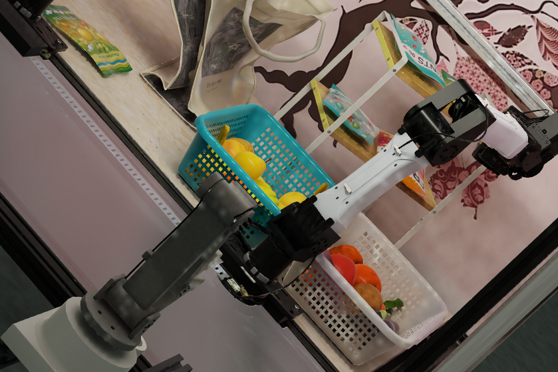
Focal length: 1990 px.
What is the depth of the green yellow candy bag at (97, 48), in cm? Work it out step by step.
True size ≈ 17.5 cm
Edges: (53, 4), (122, 72)
Size in pixels = sqrt((122 - 53)^2 + (72 - 4)^2) = 97 px
Depth = focal length * true size / size in pixels = 1990 * 17.5 / 97 = 359.0 cm
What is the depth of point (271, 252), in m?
3.275
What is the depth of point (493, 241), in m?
4.020
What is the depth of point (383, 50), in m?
3.732
